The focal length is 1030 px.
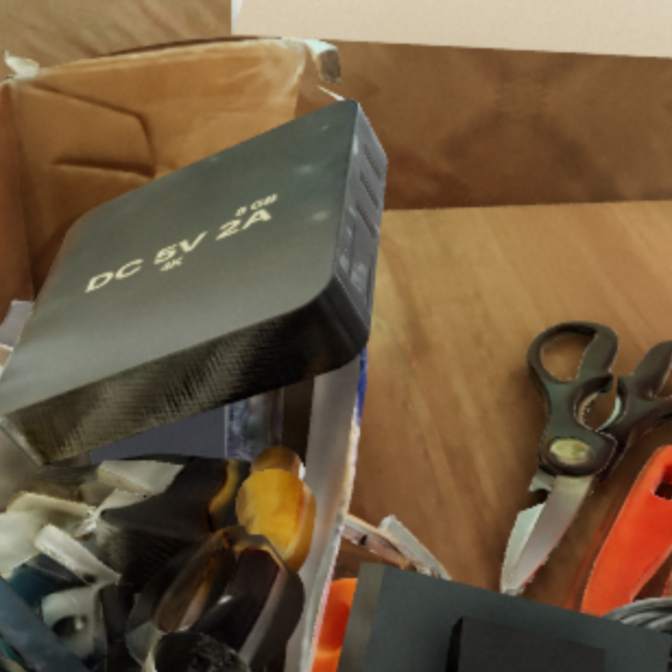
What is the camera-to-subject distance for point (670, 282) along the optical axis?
0.537 meters

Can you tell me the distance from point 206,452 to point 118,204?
0.096 metres

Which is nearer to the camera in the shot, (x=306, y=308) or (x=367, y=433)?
(x=306, y=308)

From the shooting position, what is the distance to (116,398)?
28.8cm

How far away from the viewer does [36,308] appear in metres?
0.342

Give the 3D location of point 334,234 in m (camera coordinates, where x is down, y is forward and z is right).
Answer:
(-0.027, 0.284, 0.000)

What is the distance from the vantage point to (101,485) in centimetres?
31.2

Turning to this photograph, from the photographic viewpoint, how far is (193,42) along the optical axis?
1.475 feet

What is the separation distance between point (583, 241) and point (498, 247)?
49mm

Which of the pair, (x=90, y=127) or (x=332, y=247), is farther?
(x=90, y=127)

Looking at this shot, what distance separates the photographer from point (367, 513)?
0.383 metres

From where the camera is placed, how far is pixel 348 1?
0.905 meters

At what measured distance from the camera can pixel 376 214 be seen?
0.322 m

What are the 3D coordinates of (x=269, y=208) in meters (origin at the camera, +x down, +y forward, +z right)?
(-0.038, 0.316, -0.020)

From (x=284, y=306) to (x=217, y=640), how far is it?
8.6cm

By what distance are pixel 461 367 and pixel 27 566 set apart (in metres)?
0.234

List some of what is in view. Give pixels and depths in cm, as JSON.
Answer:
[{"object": "orange knife", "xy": [620, 568], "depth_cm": 35.1}, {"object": "black scissors", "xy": [577, 474], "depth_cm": 38.5}, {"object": "black media box", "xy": [79, 376], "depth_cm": 29.1}]

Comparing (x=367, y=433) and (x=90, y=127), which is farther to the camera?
(x=90, y=127)
